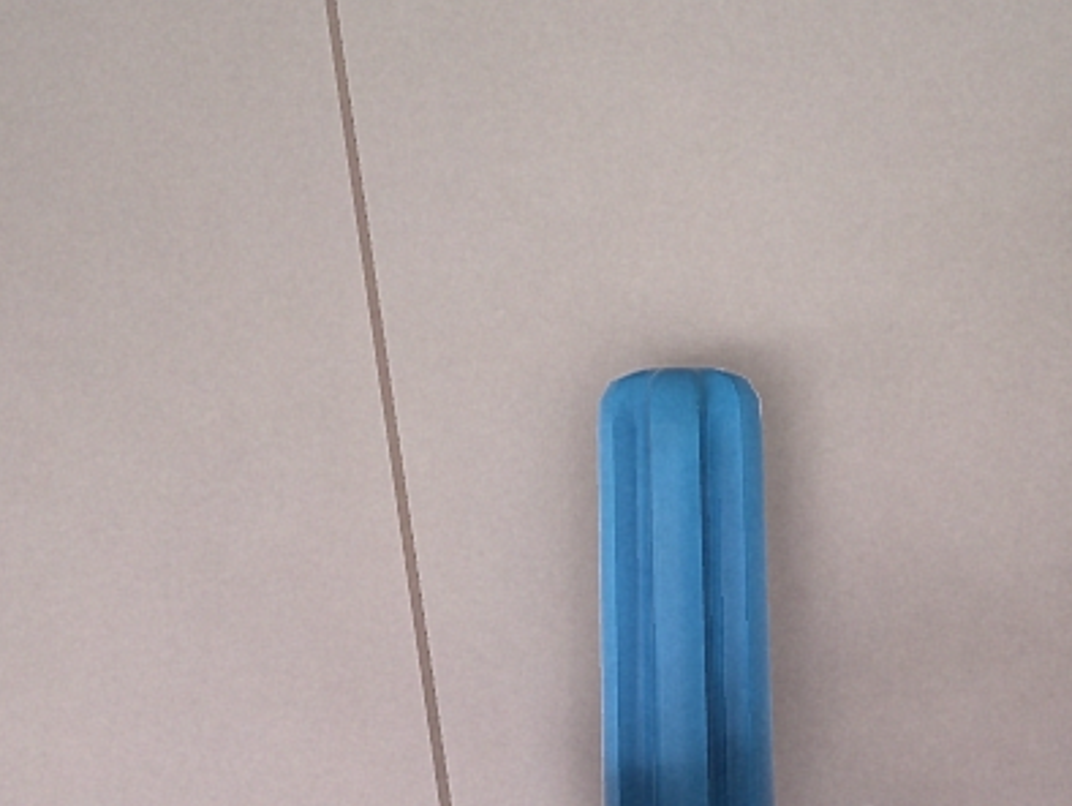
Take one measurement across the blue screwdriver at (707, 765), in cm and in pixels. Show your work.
Actual size ≈ 2.4 cm
Opposite edges: (601, 767), (772, 765)
Apparent size = √((772 - 601)² + (767 - 765)²) = 171 px
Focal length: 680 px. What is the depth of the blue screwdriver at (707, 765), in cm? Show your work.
Depth = focal length × actual size / apparent size = 680 × 2.4 / 171 = 9.5 cm
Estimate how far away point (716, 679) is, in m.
0.093
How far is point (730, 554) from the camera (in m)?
0.094
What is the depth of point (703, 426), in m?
0.094
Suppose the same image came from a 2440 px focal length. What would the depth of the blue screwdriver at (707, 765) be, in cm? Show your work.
Depth = focal length × actual size / apparent size = 2440 × 2.4 / 171 = 34.2 cm
